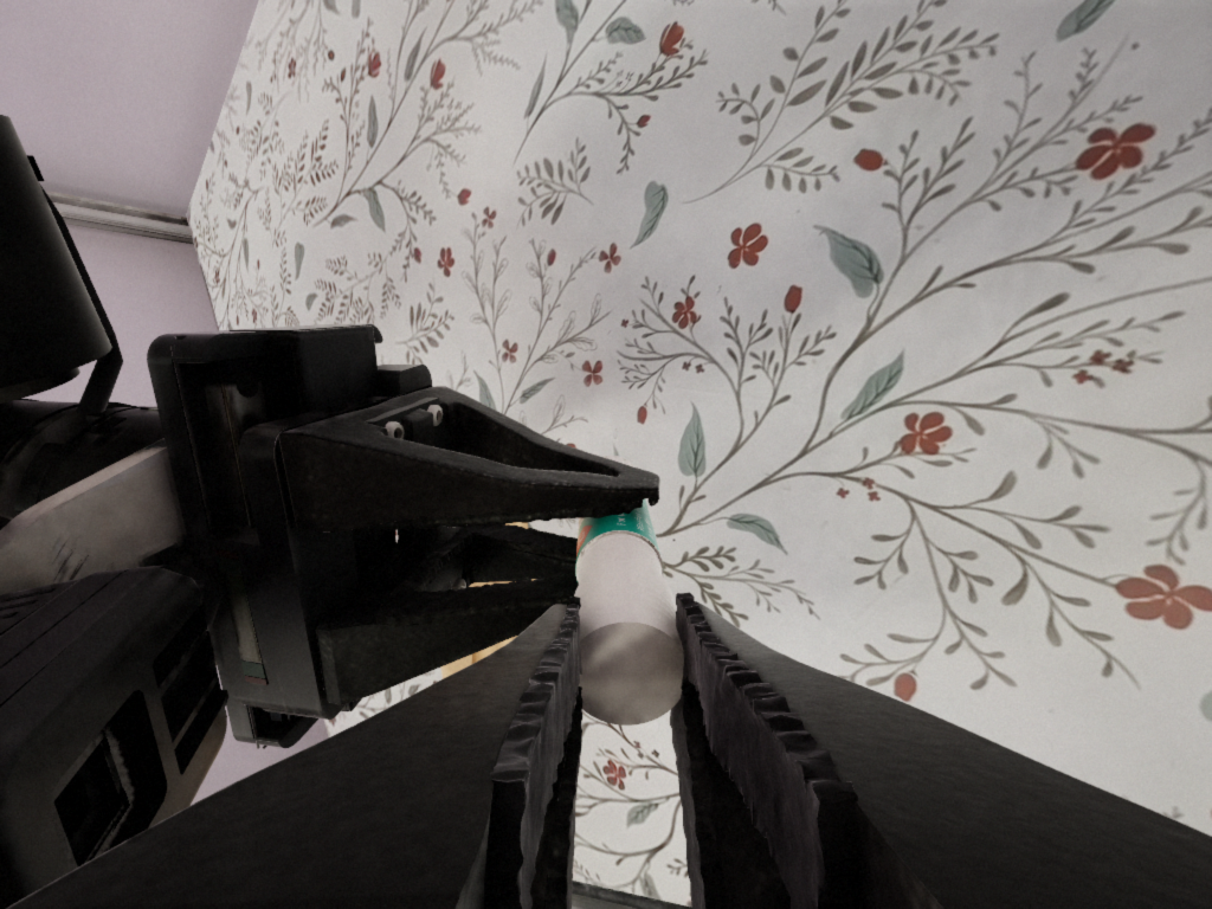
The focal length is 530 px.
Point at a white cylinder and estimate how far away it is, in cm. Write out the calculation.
Position in the image: (642, 625)
Edge pixels: (625, 561), (634, 724)
Apparent size = √((634 - 625)² + (724 - 561)²) = 163 px
Actual size ≈ 2.7 cm
Depth = focal length × actual size / apparent size = 530 × 2.7 / 163 = 8.8 cm
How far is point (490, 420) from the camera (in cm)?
15.0
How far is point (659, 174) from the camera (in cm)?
23.0
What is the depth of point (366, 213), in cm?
37.8
